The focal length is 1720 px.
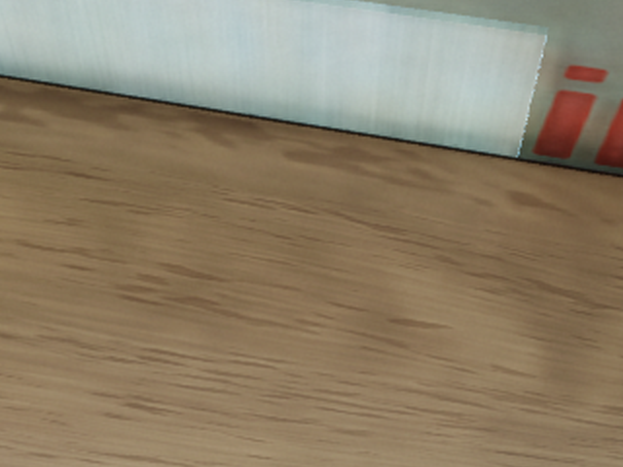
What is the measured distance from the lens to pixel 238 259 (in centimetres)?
29.9

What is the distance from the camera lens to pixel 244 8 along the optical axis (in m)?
0.283

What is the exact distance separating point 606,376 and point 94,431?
0.086m

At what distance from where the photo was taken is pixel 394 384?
28.9cm

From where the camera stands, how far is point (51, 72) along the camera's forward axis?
1.029 feet

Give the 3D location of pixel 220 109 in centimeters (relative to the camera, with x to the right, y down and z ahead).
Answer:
(-1.6, -2.2, 31.2)

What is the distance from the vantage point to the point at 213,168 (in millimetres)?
306

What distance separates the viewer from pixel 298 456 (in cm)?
28.3

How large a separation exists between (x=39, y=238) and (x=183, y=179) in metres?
0.027

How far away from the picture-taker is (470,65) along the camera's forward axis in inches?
11.25

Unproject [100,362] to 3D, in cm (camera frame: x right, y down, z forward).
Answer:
(-3.6, 2.2, 29.0)

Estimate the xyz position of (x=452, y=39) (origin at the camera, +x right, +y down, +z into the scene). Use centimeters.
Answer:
(2.3, -3.1, 28.0)

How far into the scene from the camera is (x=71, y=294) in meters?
0.296

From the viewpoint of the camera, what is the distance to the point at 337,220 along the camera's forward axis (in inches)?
11.89
